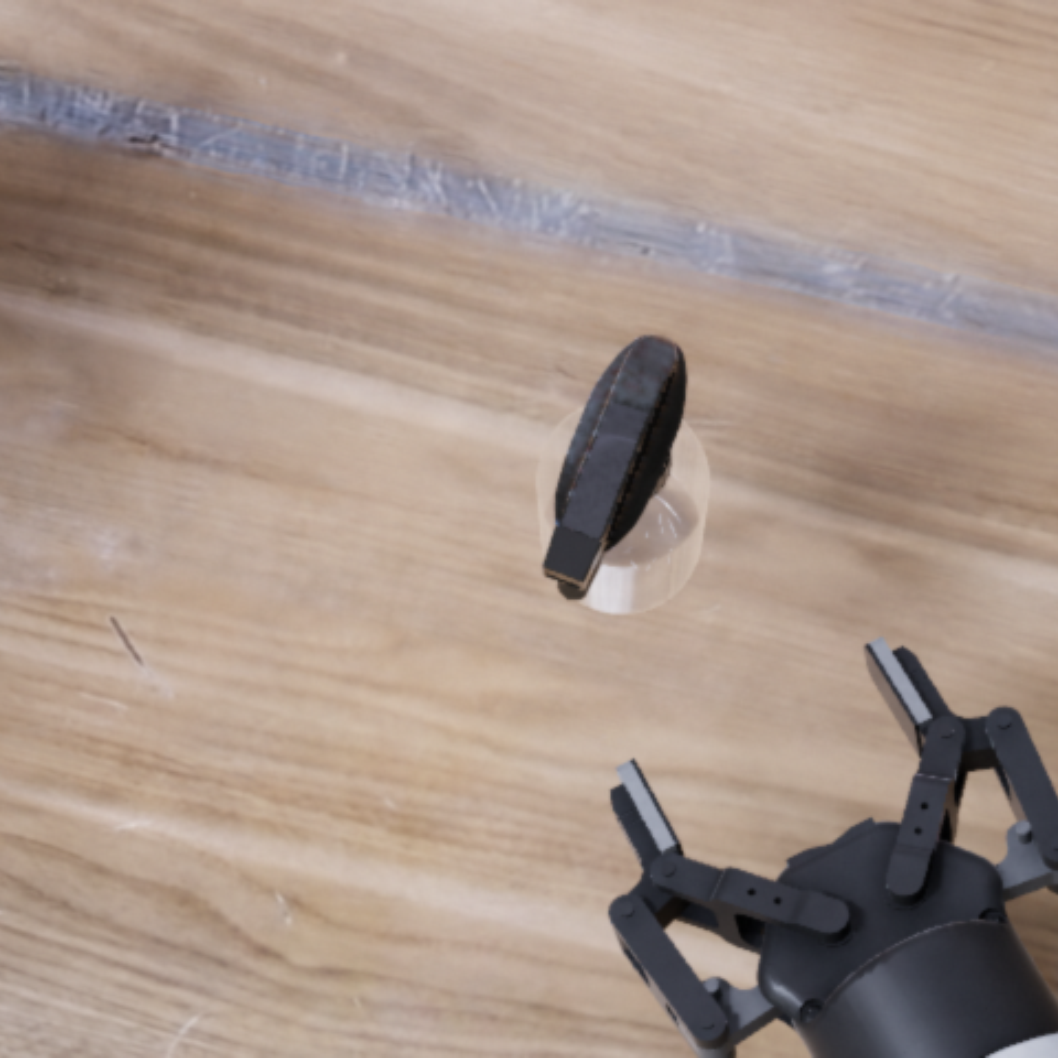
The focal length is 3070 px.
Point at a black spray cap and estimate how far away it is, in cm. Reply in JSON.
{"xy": [633, 450], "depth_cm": 97.4}
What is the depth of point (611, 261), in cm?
117.7
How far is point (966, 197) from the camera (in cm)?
118.9
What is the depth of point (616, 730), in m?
1.137
